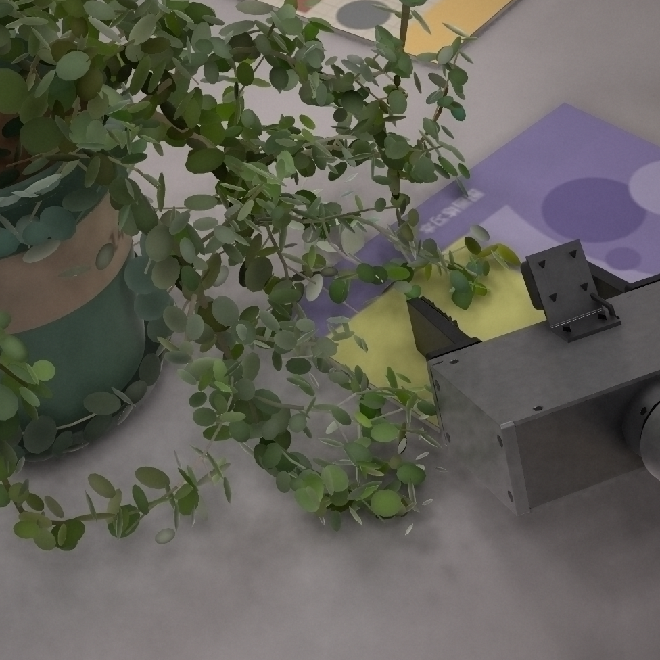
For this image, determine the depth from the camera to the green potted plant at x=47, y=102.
Approx. 26.0 in.
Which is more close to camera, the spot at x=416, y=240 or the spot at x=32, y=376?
The spot at x=32, y=376.
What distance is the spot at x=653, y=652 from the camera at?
Approx. 26.5 in.
